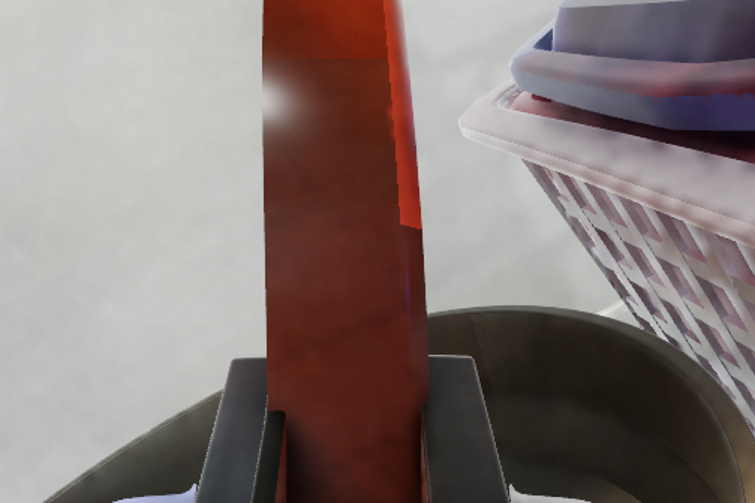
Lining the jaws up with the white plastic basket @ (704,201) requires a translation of two inches to the right and one inch up.
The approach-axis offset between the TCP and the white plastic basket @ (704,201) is one inch.
